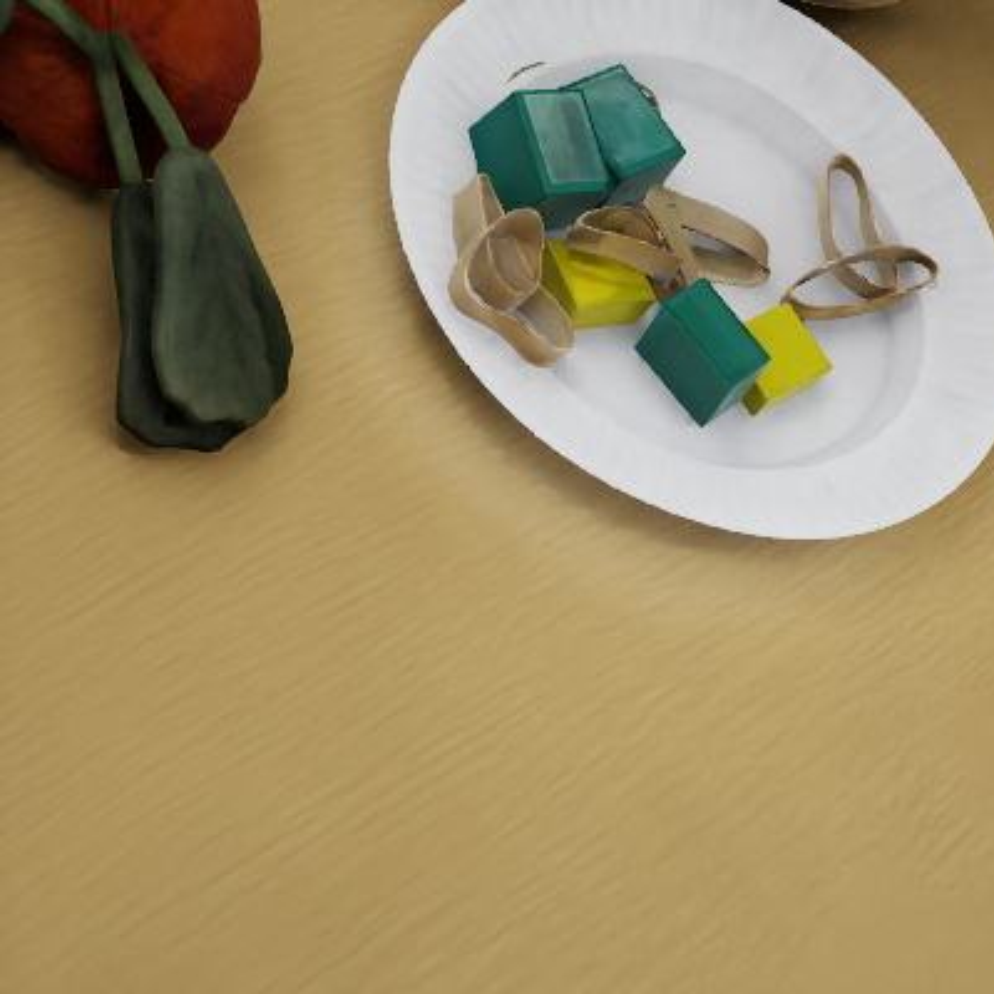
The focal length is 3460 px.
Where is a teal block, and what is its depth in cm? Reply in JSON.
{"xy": [711, 354], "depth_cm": 108.0}
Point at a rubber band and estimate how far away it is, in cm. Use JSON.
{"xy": [508, 264], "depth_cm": 108.2}
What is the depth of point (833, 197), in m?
1.180
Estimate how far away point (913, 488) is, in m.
1.105
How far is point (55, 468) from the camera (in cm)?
98.3
